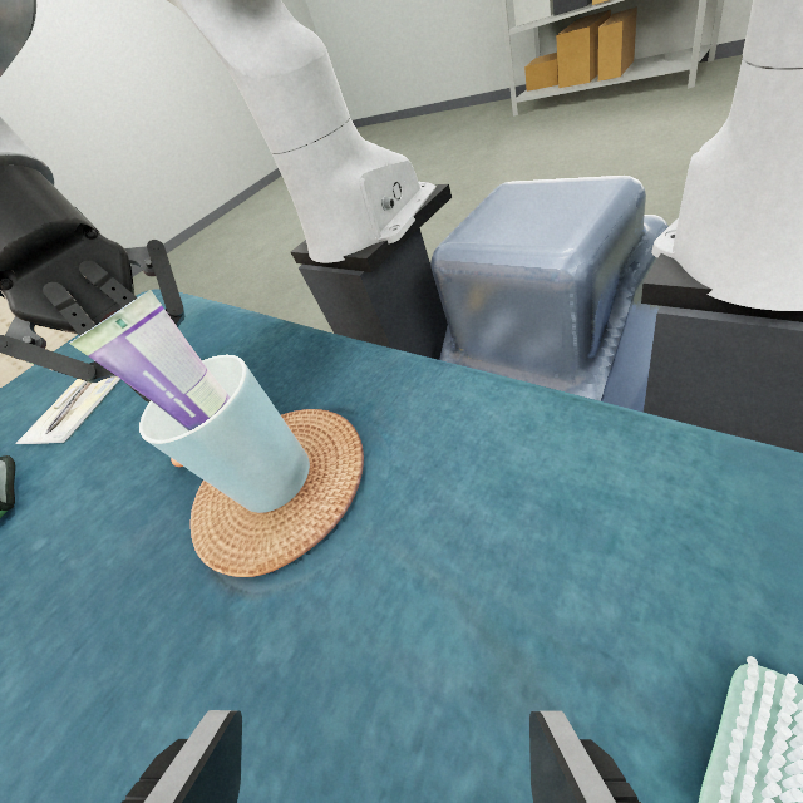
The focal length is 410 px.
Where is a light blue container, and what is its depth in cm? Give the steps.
Position in the image: (233, 439)
Opposite edges: (193, 472), (275, 407)
Size in the image = sqrt((275 - 193)**2 + (472 - 407)**2) = 105 px
Real size ~ 6.9 cm
Distance = focal length * real size / size in the image = 410 * 6.9 / 105 = 26.9 cm
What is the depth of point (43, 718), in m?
0.275
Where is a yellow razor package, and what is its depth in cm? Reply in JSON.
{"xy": [53, 419], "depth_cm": 52.2}
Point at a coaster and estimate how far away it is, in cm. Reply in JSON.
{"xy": [329, 456], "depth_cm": 34.5}
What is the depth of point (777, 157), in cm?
25.0
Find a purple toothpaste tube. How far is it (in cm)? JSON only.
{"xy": [154, 354], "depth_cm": 25.2}
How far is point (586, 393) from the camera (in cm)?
52.2
